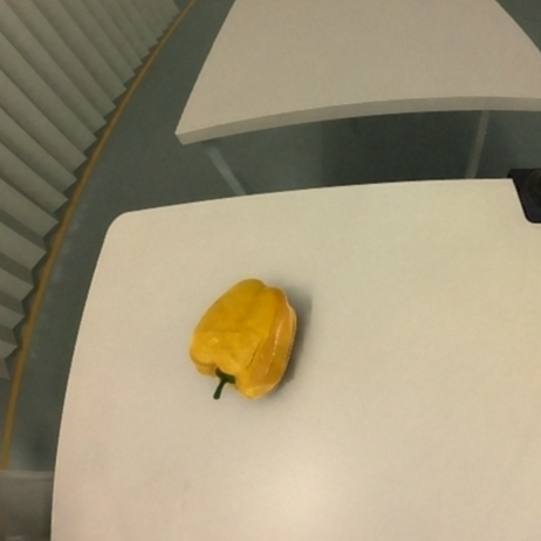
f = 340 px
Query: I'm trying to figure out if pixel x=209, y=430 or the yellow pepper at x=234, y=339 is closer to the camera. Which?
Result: yellow pepper at x=234, y=339
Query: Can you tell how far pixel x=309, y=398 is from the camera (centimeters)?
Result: 27.4
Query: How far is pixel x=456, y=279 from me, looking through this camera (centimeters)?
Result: 27.3
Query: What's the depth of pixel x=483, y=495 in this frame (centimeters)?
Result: 19.3
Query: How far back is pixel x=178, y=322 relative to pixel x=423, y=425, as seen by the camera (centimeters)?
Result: 10.9
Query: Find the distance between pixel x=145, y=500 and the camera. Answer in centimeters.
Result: 27.2
